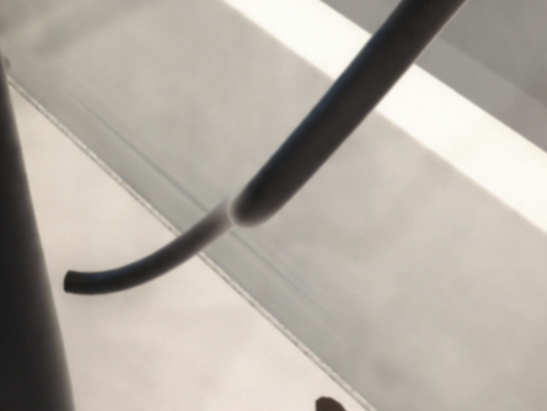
Tell me the distance from the viewpoint to the surface at 219,278. Close to 35.2 cm.
Which is the more distant of the surface at 300,134 and the surface at 165,309? The surface at 165,309 is farther.
how far the surface at 171,337 from the surface at 219,278 Close to 2.8 cm.
Tell me how far into the scene the surface at 505,76 sits, measured from the camera. It's about 24.5 cm away.
Relative to the camera, is the surface at 318,167 farther off than the surface at 171,337? True or false? false
How far off is the surface at 274,209 from whoever took this picture? It's roughly 17.0 cm from the lens.
